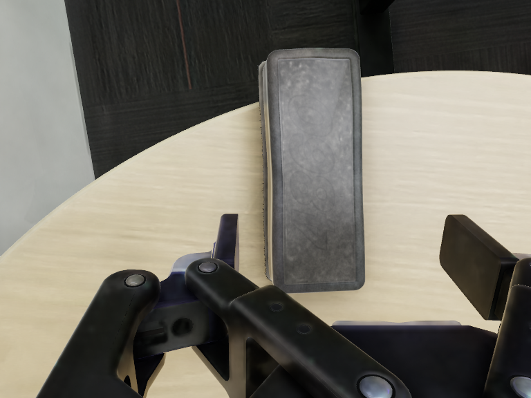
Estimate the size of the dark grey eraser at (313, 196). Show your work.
Physical size ≈ 12.4 cm
Edges: (308, 47), (317, 292)
Apparent size = √((317 − 308)² + (292 − 47)²) = 245 px
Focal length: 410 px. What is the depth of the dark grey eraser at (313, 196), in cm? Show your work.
Depth = focal length × physical size ÷ apparent size = 410 × 12.4 ÷ 245 = 20.8 cm
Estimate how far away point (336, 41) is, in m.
0.91
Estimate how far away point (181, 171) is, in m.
0.24
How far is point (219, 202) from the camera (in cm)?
23.8
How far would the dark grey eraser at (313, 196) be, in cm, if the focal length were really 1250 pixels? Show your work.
Depth = focal length × physical size ÷ apparent size = 1250 × 12.4 ÷ 245 = 63.3 cm
